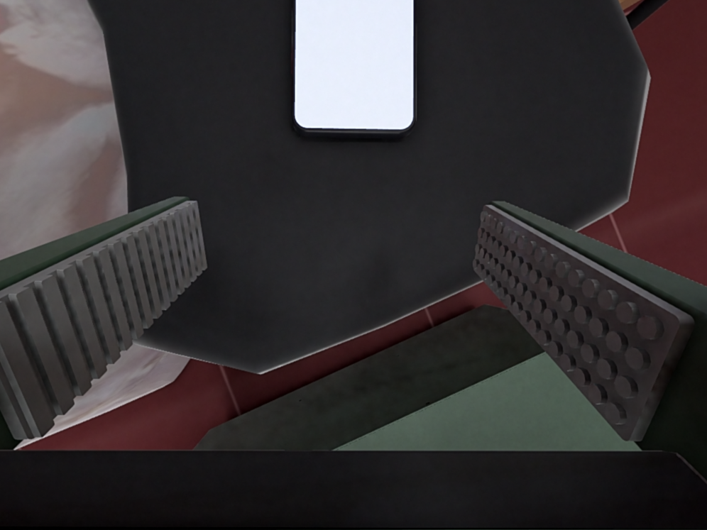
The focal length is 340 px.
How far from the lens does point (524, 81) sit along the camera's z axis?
7.99 inches

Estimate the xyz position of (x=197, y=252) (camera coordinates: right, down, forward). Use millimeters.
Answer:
(-47, -4, 104)

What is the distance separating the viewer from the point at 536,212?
8.04 inches

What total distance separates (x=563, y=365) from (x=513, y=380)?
0.312 meters

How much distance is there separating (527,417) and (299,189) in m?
0.313

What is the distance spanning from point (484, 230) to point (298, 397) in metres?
0.508

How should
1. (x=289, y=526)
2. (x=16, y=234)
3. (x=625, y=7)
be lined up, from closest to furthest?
1. (x=289, y=526)
2. (x=16, y=234)
3. (x=625, y=7)

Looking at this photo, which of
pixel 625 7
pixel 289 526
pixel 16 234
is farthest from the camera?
pixel 625 7

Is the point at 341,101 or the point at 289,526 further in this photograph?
the point at 341,101

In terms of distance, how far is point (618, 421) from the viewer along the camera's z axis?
0.052m

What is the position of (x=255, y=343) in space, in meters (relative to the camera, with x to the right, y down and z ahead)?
(-0.057, 0.046, 0.199)

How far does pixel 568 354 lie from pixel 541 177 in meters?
0.170

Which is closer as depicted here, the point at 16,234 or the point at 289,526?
the point at 289,526

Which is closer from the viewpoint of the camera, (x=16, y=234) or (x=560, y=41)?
(x=560, y=41)

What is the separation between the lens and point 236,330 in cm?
19.8

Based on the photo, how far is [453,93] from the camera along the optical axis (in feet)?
0.660

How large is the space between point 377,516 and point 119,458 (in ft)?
0.058

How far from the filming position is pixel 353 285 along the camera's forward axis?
200 mm

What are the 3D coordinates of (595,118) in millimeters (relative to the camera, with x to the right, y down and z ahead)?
(143, -87, 205)

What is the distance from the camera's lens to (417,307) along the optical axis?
215mm

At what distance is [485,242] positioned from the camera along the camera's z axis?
0.105 m

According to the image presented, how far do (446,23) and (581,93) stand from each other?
0.090 metres

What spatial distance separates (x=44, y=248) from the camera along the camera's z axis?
60 mm
